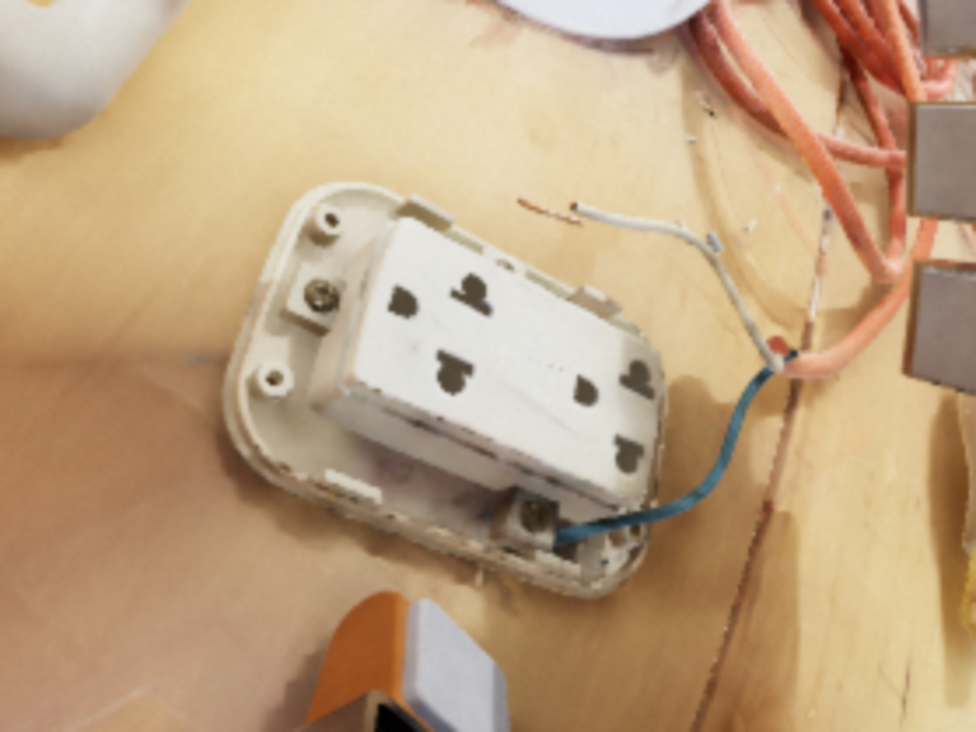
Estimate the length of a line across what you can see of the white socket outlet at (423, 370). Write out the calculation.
Actual size ≈ 8.4 cm
Edges: (249, 305), (660, 460)
Size in the image = sqrt((660 - 249)^2 + (460 - 305)^2) = 439 px
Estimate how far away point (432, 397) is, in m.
0.142
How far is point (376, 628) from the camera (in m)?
0.125
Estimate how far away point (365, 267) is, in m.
0.152
